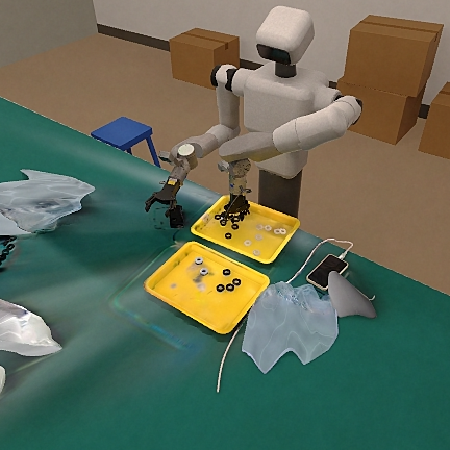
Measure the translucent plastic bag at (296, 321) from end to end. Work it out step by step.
Real span ≈ 28.4 cm
Opposite edges: (245, 334), (336, 312)
Apparent span = √((336 - 245)² + (334 - 312)²) = 94 px
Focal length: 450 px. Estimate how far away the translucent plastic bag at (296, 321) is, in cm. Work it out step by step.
Distance = focal length × real span / apparent span = 450 × 28.4 / 94 = 136.0 cm
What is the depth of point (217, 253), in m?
1.518
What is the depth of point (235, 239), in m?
1.612
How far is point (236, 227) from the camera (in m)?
1.648
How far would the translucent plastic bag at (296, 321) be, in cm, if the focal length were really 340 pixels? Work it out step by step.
Distance = focal length × real span / apparent span = 340 × 28.4 / 94 = 102.7 cm
